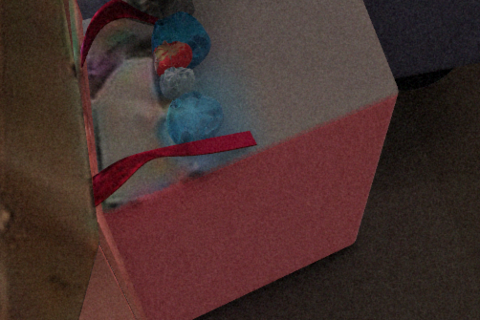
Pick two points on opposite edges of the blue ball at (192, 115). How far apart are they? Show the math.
True size ≈ 4.6 cm
Edges: (166, 121), (222, 110)
Size in the image = √((222 - 166)² + (121 - 110)²) = 57 px
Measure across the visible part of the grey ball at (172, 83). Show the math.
True size ≈ 2.8 cm
Edges: (159, 83), (193, 83)
Size in the image = 193 - 159 = 34 px
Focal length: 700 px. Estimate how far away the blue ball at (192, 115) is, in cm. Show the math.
Depth = focal length · true size / size in the image = 700 · 4.6 / 57 = 56.5 cm
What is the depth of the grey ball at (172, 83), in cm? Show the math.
Depth = focal length · true size / size in the image = 700 · 2.8 / 34 = 57.6 cm
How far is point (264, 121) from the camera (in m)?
0.594
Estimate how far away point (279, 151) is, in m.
0.593
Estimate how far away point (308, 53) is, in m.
0.637
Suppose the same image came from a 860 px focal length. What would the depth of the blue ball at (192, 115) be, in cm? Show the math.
Depth = focal length · true size / size in the image = 860 · 4.6 / 57 = 69.4 cm
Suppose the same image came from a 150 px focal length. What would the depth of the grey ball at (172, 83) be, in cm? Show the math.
Depth = focal length · true size / size in the image = 150 · 2.8 / 34 = 12.4 cm
